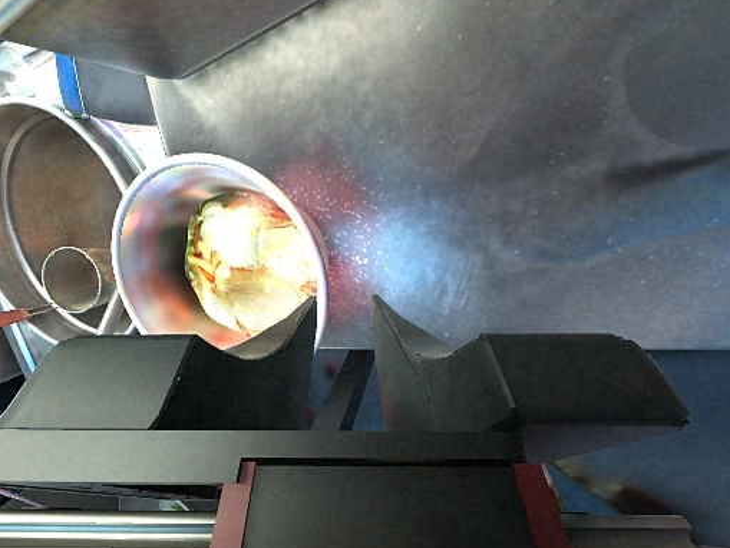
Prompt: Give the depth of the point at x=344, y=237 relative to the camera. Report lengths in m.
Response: It's roughly 0.250 meters from the lens.

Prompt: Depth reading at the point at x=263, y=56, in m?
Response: 0.224 meters, roughly.

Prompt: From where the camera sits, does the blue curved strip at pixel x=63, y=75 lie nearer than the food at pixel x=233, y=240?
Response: no

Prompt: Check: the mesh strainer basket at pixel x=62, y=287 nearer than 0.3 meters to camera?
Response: no

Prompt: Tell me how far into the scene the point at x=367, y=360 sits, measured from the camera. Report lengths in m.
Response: Its depth is about 0.724 meters.

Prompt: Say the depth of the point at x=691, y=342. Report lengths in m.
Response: About 0.221 meters.

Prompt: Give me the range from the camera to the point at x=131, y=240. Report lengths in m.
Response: Maybe 0.196 meters.

